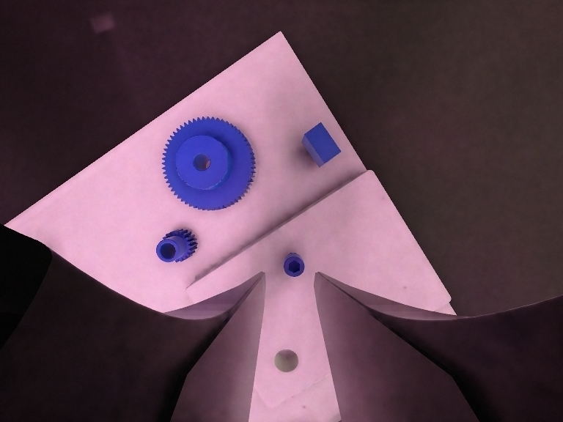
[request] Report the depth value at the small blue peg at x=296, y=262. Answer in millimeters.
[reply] About 127 millimeters
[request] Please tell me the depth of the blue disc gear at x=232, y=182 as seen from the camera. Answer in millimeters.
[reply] About 137 millimeters
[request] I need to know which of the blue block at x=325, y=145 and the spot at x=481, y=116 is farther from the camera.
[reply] The spot at x=481, y=116
